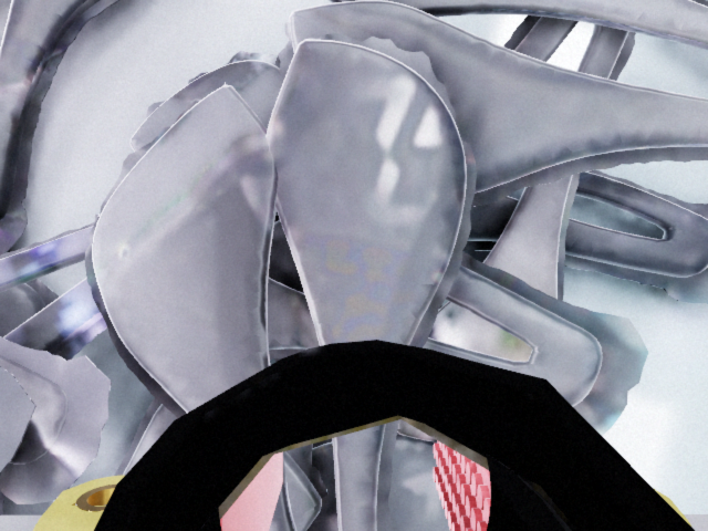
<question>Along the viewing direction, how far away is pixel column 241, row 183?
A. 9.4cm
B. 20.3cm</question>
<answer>B</answer>
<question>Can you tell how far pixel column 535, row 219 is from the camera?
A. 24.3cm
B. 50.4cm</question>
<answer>A</answer>
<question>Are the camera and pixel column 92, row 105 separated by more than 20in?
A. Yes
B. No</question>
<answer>B</answer>
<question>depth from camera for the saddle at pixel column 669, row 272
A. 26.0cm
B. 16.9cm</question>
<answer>A</answer>
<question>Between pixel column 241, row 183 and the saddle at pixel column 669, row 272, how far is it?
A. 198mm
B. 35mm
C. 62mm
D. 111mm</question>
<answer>A</answer>
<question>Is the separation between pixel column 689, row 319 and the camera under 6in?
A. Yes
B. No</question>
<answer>B</answer>
